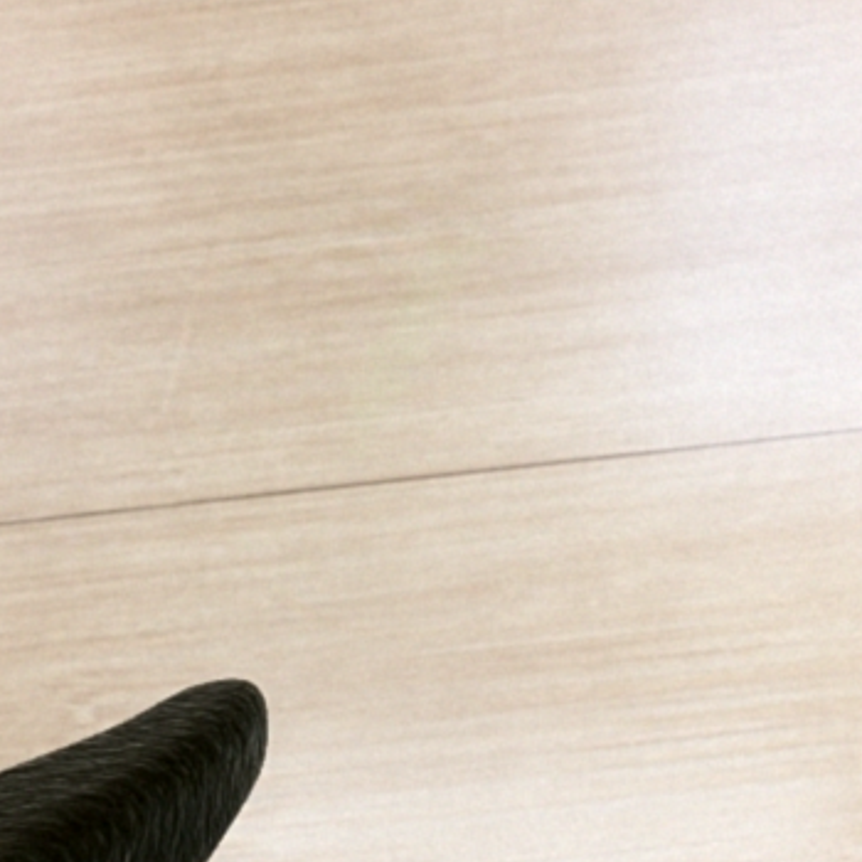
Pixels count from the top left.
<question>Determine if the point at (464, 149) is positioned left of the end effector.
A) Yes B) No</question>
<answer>A</answer>
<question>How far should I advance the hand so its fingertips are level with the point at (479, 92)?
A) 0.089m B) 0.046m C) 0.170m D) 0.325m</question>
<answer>A</answer>
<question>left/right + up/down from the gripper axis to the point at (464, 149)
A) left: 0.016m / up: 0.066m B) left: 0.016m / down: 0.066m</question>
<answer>A</answer>
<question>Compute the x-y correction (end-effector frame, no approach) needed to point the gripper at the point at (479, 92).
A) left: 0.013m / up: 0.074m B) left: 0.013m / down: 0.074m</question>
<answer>A</answer>
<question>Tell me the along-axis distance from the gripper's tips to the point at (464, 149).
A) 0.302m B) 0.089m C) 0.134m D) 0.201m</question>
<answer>B</answer>
